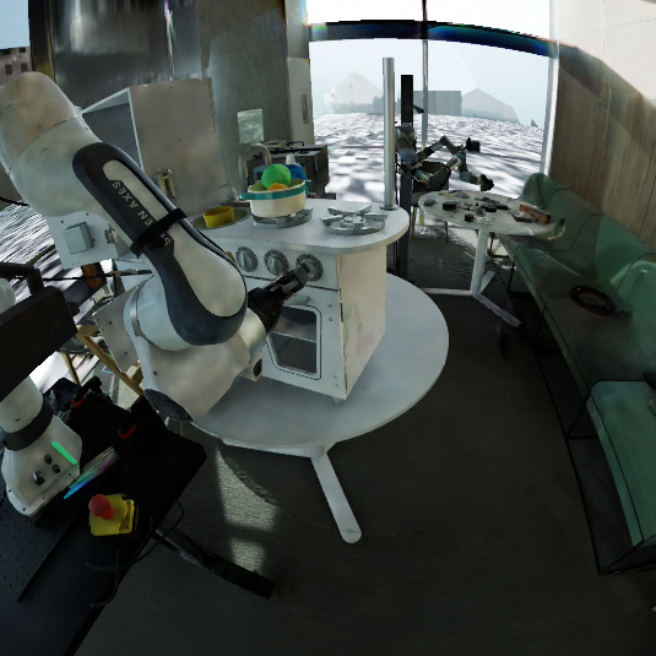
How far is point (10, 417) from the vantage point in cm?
45.6

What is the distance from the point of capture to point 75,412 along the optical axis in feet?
2.421

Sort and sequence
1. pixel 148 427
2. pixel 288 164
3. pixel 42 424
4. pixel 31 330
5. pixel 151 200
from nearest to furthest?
pixel 31 330, pixel 151 200, pixel 42 424, pixel 148 427, pixel 288 164

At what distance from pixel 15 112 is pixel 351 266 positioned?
62.3 cm

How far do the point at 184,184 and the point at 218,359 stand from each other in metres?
0.655

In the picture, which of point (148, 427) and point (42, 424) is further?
point (148, 427)

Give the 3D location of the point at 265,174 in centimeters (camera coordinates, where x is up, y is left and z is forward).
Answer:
(32.8, 13.6, 72.6)

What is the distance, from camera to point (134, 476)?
60.7 cm

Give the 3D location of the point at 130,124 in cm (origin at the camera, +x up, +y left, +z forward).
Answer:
(62.2, 60.1, 87.5)

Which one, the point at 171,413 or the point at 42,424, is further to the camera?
the point at 42,424

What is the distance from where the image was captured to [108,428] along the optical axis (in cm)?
69.5

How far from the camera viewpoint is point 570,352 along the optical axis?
1.606 meters

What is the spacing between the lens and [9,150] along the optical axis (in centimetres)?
24.7

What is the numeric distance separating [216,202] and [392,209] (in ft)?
1.720

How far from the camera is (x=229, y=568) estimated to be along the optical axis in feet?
3.654

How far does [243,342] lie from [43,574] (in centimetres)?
59.4

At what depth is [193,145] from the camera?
852 millimetres
